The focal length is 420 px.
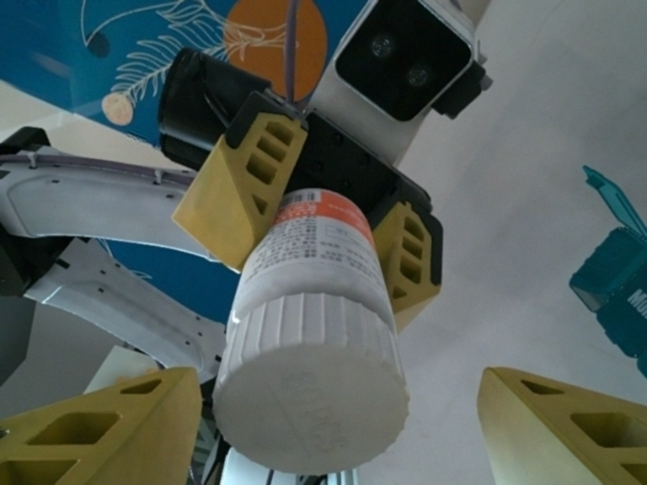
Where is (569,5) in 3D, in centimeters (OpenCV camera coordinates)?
(21.8, -21.0, 36.9)

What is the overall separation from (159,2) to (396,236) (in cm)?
63.0

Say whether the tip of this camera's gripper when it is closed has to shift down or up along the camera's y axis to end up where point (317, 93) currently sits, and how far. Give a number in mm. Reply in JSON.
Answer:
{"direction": "up", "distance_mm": 102}

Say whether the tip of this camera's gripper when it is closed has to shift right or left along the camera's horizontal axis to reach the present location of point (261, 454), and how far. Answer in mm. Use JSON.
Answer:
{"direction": "left", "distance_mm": 17}

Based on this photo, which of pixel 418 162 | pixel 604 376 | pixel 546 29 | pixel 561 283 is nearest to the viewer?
pixel 604 376

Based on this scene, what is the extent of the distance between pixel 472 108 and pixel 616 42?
189 mm

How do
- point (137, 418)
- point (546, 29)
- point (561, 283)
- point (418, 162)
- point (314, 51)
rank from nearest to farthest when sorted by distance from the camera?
point (137, 418)
point (561, 283)
point (546, 29)
point (418, 162)
point (314, 51)

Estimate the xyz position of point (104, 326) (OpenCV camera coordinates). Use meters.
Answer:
(-0.221, 0.085, 0.422)

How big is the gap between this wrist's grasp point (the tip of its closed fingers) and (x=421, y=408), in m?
0.278

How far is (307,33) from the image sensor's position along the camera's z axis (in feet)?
2.073

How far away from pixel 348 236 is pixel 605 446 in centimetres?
7.2

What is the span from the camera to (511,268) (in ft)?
1.003

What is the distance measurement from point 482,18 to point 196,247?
1.634 ft

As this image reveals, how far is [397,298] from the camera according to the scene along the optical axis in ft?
0.483

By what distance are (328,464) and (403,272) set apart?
0.268 feet

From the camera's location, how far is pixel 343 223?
0.407 ft

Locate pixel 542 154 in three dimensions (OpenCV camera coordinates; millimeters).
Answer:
(170, -68, 324)

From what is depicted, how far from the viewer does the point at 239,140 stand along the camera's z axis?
0.447 feet

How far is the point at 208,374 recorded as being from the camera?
1.474 ft

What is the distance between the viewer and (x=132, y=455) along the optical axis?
6.4 centimetres

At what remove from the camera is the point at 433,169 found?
517 mm

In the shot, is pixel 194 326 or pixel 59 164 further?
pixel 194 326

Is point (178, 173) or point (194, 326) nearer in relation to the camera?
point (178, 173)

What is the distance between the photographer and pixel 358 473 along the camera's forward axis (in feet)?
1.312

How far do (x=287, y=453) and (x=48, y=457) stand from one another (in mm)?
49

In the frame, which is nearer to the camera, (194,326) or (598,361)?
(598,361)

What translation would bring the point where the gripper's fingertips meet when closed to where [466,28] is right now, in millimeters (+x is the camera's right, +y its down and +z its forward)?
(49, -111, 56)
